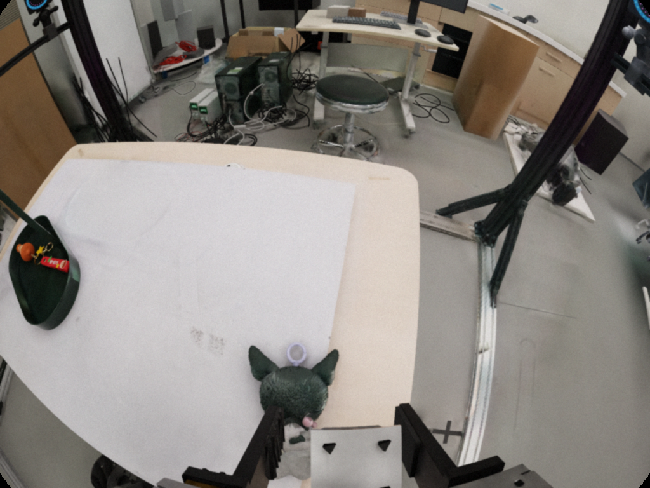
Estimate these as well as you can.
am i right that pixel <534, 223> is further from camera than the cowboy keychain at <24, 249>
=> Yes.
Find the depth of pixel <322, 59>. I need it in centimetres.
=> 143.9 centimetres.
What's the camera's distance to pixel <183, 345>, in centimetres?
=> 29.6 centimetres.
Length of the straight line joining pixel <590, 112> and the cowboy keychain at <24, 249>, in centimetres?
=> 151.8 centimetres.
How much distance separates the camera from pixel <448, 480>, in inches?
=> 2.8 inches.
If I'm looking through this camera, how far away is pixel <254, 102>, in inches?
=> 62.0 inches.
